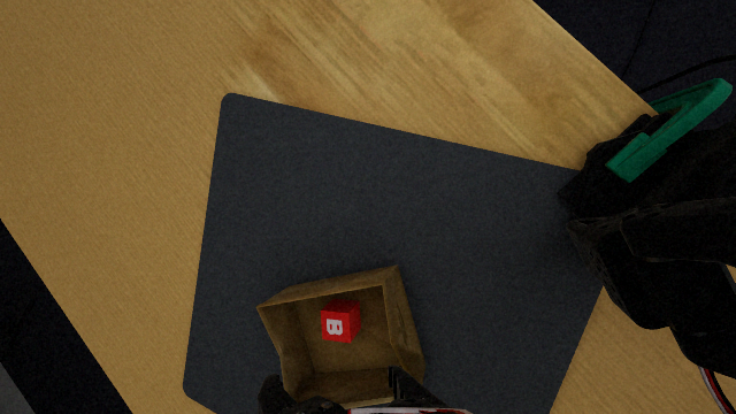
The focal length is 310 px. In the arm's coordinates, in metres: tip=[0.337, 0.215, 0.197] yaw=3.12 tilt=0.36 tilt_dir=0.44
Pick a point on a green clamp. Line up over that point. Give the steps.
Green clamp: at (691, 100)
Going straight down, the gripper lands at: (402, 299)
Gap right in the picture ≈ 0.193 m
Gap up in the picture ≈ 0.166 m
Picture right, in the arm's axes = (cos(yaw), sin(yaw)) = (cos(3.12), sin(3.12)) = (-1.000, 0.022)
Picture up, in the arm's axes = (-sin(yaw), cos(yaw)) = (-0.022, -1.000)
Move = gap right · picture right + gap up · picture up = 0.193 · (-1.000, 0.022) + 0.166 · (-0.022, -1.000) = (-0.197, -0.162) m
Goal = tip + move = (0.337, 0.215) + (-0.197, -0.162) = (0.140, 0.053) m
Length of the move = √((-0.197)² + (-0.162)²) = 0.255 m
Lined up to begin with (within 0.02 m)? 0.255 ≥ 0.02, so no
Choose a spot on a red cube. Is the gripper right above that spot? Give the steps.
Red cube: at (332, 315)
Going straight down, the gripper lands at: (402, 299)
Gap right in the picture ≈ -0.061 m
Gap up in the picture ≈ -0.015 m
Picture right, in the arm's axes = (cos(yaw), sin(yaw)) = (cos(3.12), sin(3.12)) = (-1.000, 0.022)
Picture up, in the arm's axes = (-sin(yaw), cos(yaw)) = (-0.022, -1.000)
Move = gap right · picture right + gap up · picture up = -0.061 · (-1.000, 0.022) + (-0.015) · (-0.022, -1.000) = (0.061, 0.014) m
Goal = tip + move = (0.337, 0.215) + (0.061, 0.014) = (0.398, 0.229) m
Length of the move = √(0.061² + 0.014²) = 0.063 m
Lined up (within 0.02 m)? 0.063 ≥ 0.02, so no
